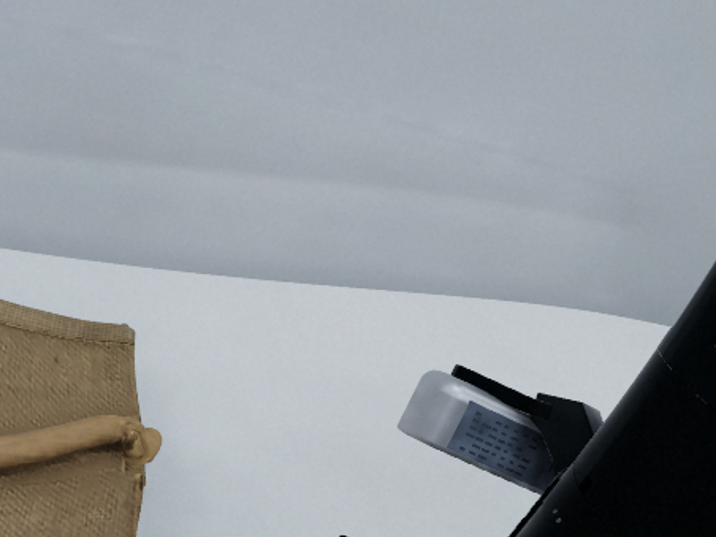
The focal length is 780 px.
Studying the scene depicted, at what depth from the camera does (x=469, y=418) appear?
0.868 ft

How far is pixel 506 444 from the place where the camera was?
0.267m

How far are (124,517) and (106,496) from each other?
0.043ft

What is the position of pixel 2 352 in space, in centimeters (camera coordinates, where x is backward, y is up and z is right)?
(-35.2, -4.3, -17.1)

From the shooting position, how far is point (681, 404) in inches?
6.96

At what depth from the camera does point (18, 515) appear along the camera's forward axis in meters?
0.275

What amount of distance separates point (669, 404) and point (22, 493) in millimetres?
241

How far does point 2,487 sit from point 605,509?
0.229 m

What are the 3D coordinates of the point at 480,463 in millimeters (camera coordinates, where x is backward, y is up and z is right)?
(-266, -67, 44)

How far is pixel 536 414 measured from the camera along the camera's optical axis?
0.260 metres

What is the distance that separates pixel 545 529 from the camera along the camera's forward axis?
200 mm

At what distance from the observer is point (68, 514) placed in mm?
285

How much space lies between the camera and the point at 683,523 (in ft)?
0.565

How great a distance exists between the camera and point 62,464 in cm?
30.9

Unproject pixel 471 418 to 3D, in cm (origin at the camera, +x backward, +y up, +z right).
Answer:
(-26.5, -5.1, 3.9)
